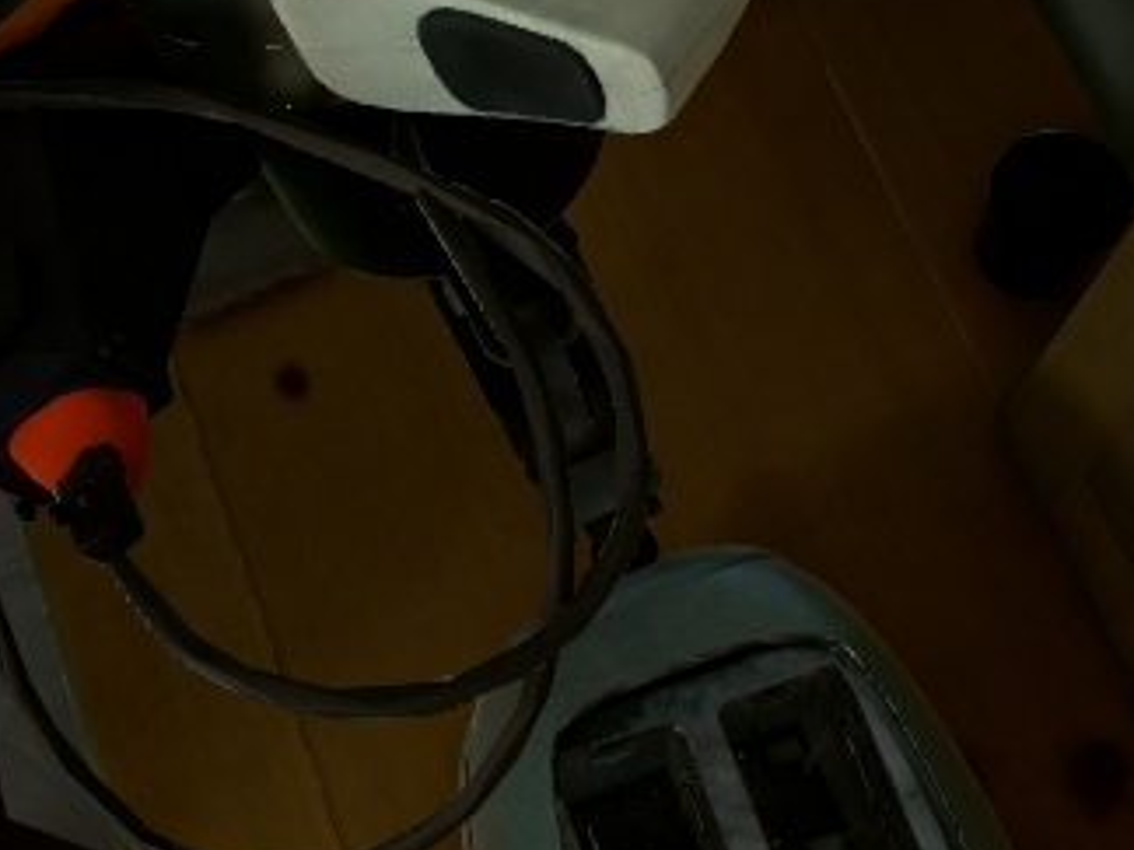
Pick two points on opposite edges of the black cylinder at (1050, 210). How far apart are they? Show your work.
True size ≈ 6.8 cm
Edge pixels: (1000, 286), (1098, 140)
Size in pixels = √((1098 - 1000)² + (286 - 140)²) = 176 px
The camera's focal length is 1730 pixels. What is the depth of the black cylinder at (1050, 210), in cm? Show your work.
Distance = focal length × true size / size in pixels = 1730 × 6.8 / 176 = 66.8 cm
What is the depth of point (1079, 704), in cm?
66.9
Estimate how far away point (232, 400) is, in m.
0.732
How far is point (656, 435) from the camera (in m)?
0.714
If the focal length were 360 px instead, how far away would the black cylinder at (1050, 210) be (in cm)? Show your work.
Distance = focal length × true size / size in pixels = 360 × 6.8 / 176 = 13.9 cm
